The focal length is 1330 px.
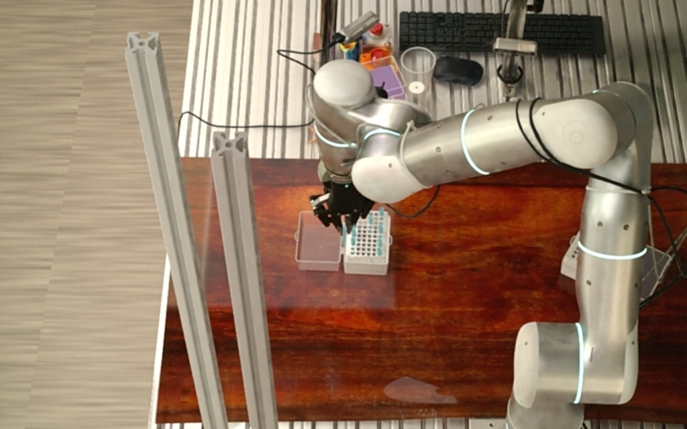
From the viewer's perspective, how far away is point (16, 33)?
13.193 feet

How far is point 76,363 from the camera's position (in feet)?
11.05

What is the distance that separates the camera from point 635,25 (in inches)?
118.29

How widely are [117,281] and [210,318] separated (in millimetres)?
997

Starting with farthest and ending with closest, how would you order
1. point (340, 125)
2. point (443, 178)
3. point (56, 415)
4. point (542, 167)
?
point (56, 415) → point (542, 167) → point (340, 125) → point (443, 178)

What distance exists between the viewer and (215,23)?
3.02m

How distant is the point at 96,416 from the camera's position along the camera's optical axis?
10.765 feet

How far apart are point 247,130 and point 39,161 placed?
3.605 ft

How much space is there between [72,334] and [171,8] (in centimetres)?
116.2

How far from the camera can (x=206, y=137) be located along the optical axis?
111.41 inches

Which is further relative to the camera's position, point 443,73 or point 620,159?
point 443,73

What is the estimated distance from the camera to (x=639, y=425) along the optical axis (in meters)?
2.45

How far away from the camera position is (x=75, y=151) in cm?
376.0

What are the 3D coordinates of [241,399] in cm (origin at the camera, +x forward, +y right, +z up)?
(246.9, -19.0, -34.5)

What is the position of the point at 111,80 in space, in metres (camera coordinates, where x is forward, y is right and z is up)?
(3.910, -0.682, 0.394)

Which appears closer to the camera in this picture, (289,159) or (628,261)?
(628,261)

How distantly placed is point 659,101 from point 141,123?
1.81 meters
